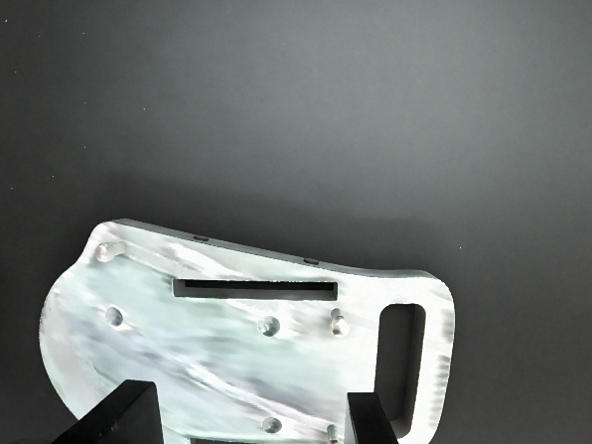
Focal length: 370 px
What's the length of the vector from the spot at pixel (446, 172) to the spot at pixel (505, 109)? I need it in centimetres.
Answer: That's roughly 6.4 centimeters.
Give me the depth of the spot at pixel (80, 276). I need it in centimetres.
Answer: The spot at pixel (80, 276) sits about 20.7 centimeters away.
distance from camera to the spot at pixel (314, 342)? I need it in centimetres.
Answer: 20.5 centimeters from the camera.
